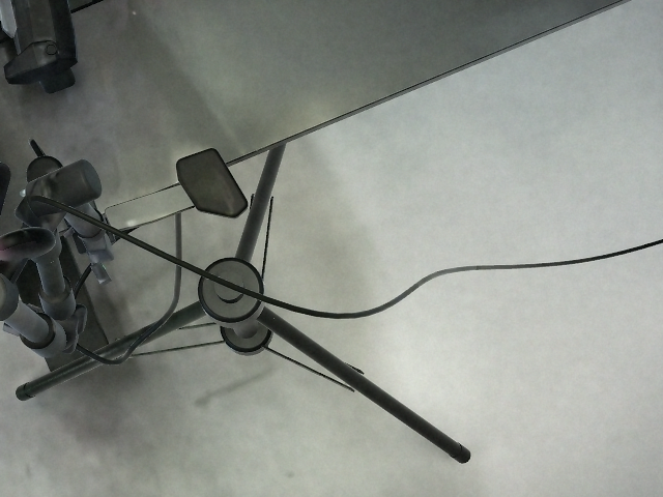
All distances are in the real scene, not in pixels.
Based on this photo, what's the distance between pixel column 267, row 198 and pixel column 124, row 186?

1.7 feet

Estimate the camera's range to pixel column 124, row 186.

5.7 feet

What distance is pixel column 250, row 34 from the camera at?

5.8 feet

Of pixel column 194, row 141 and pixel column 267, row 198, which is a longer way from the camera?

pixel column 267, row 198

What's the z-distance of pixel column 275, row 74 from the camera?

5.7 feet

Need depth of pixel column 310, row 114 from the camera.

5.7 feet

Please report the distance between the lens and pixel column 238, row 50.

5.7 feet

